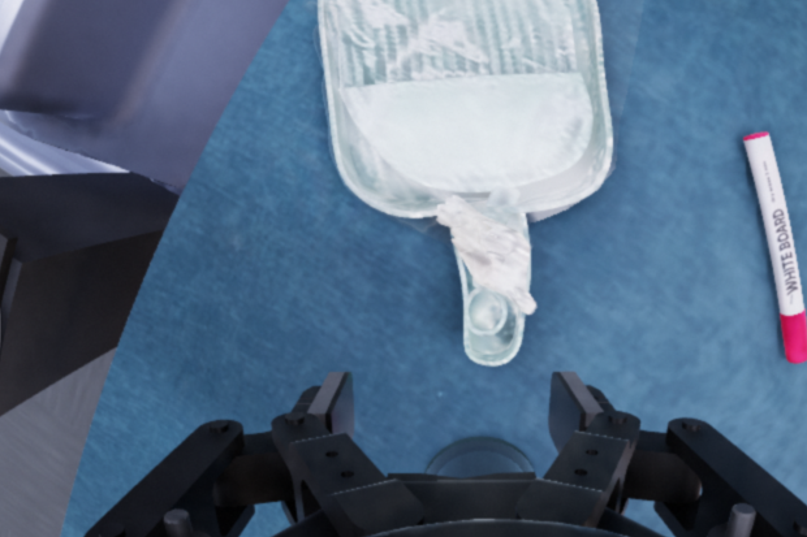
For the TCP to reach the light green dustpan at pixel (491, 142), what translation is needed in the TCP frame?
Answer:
Right: 22 mm, up: 89 mm, forward: 108 mm.
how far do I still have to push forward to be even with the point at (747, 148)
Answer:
Roughly 126 mm.
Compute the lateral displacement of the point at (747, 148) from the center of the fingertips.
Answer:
Right: 173 mm.
